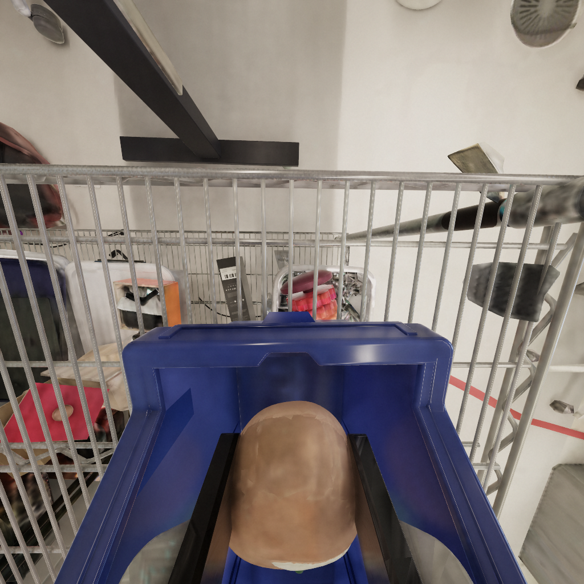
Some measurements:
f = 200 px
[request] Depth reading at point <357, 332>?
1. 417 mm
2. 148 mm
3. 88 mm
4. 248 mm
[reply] 3
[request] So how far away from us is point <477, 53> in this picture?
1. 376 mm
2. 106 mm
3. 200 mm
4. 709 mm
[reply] 4
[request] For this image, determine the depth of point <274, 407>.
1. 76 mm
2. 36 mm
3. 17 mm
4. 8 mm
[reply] 1
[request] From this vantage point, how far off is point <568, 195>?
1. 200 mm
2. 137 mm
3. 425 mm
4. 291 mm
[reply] 2
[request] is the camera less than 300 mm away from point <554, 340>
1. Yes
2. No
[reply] 1
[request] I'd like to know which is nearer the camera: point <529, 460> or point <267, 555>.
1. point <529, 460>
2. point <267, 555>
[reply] 2
